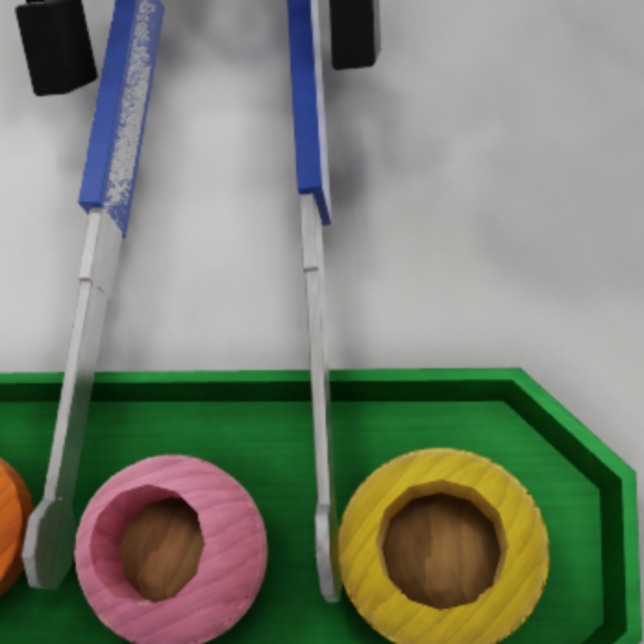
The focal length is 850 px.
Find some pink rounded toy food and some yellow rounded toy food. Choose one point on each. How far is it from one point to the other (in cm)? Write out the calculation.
Pink rounded toy food: pixel (198, 576), depth ≈ 14.6 cm
Yellow rounded toy food: pixel (422, 539), depth ≈ 15.0 cm
Difference across the image ≈ 4.0 cm
Depth difference = 15.0 − 14.6 = 0.4 cm
Distance = √(difference across the image² + depth difference²) = √(4.0² + 0.4²) = 4.0 cm
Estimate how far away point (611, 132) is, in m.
0.18
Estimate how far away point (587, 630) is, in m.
0.16
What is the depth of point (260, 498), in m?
0.17
